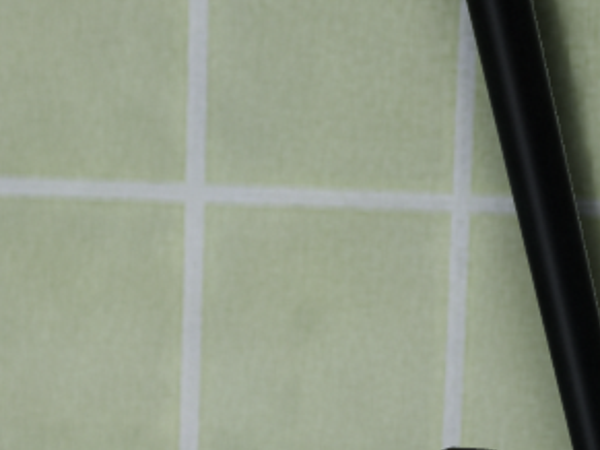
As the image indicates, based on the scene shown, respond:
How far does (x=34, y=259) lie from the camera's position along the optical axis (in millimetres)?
202

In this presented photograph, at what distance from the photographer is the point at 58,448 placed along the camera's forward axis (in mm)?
203

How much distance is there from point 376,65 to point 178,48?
0.029m

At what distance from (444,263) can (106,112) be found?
54 millimetres

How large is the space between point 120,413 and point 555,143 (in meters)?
0.074

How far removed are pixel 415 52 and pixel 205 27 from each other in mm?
31

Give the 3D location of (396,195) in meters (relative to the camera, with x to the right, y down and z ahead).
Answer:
(0.014, -0.004, 0.203)

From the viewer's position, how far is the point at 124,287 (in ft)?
0.665

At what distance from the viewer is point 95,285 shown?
203 mm

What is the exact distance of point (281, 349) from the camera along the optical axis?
0.667 ft

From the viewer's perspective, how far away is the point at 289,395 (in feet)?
0.668

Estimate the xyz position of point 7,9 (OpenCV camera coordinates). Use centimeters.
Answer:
(-4.2, -3.1, 20.1)

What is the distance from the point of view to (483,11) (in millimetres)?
194

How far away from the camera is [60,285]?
7.98 inches
